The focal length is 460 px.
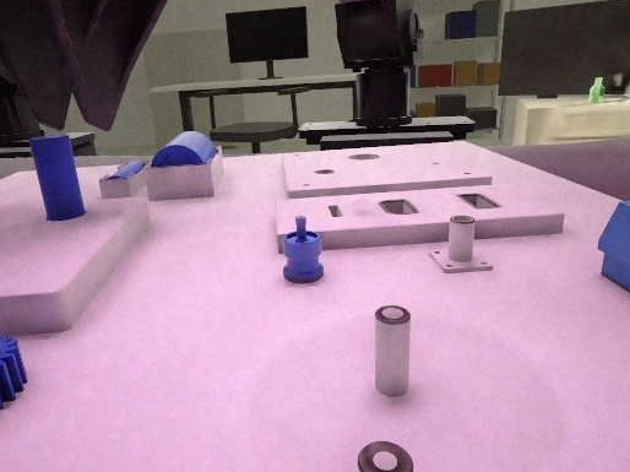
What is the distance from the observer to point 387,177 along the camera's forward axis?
0.264 metres

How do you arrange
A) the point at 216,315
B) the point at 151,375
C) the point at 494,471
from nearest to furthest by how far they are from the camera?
the point at 494,471 < the point at 151,375 < the point at 216,315

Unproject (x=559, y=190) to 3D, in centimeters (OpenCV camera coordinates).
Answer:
(12.9, -2.4, 25.4)

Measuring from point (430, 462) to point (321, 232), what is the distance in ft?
0.352

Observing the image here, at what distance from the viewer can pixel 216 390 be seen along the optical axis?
0.110m

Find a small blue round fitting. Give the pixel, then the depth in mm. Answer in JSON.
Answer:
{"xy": [299, 269], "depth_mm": 161}

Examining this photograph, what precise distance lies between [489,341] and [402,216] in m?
0.081

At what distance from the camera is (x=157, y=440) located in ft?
0.313

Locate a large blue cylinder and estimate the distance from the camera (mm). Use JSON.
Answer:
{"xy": [184, 148], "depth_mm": 264}

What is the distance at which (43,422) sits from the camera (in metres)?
0.101

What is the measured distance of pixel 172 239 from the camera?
207 millimetres

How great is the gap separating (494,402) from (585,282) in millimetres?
73

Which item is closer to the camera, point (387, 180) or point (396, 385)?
point (396, 385)

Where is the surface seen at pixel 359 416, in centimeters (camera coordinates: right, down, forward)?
(0.9, 3.9, 10.1)

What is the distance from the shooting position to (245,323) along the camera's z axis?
13.8 centimetres

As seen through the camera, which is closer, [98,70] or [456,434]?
[456,434]

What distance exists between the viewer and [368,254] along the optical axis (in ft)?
0.601

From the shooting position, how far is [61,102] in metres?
0.211
